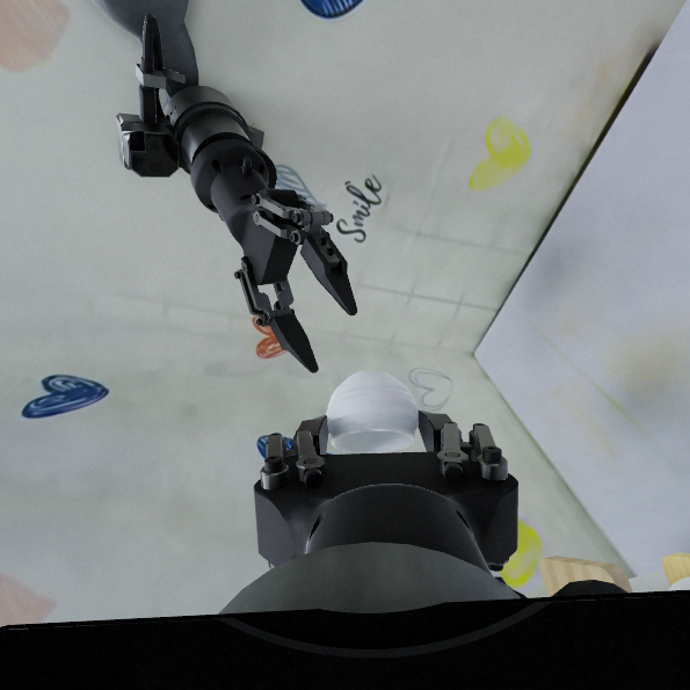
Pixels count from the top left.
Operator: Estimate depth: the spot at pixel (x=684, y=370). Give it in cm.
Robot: 31.5
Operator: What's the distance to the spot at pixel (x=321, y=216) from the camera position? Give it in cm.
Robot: 23.3
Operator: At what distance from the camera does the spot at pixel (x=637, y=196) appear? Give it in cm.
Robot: 35.8
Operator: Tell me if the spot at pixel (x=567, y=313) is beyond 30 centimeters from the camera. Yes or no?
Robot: yes
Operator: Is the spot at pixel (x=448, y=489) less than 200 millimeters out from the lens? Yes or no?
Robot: yes
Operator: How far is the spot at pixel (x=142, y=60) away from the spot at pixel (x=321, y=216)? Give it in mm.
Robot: 177
